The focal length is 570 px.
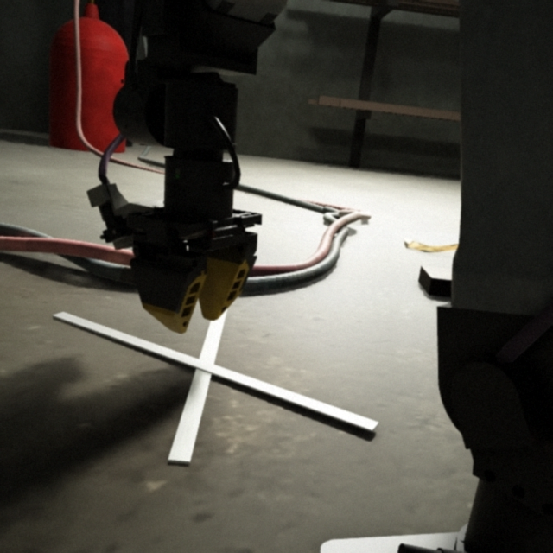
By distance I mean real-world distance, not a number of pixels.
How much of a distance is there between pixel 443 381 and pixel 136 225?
0.887 feet

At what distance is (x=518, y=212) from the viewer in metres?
0.244

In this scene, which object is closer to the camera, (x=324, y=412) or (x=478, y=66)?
(x=478, y=66)

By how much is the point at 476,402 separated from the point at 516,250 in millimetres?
67

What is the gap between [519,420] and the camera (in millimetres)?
232

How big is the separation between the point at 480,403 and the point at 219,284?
300mm

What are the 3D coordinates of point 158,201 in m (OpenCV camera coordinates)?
(-0.104, -0.066, 0.501)

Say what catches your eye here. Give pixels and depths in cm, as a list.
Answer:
- pink hose (77, 39): 212.3 cm
- grey hose (289, 201): 151.2 cm
- straight strip (157, 348): 52.4 cm

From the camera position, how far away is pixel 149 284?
45.3 centimetres

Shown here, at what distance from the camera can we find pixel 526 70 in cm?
23.8

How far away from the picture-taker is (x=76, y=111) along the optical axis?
7.139ft

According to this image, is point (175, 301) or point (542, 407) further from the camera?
point (175, 301)

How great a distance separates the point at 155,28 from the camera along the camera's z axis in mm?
409

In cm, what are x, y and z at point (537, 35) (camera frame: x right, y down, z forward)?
(10.7, -9.9, 23.4)

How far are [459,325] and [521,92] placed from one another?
10.5 cm

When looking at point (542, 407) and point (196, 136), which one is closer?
point (542, 407)

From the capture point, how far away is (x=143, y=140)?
19.61 inches

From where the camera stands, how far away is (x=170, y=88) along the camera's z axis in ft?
1.423
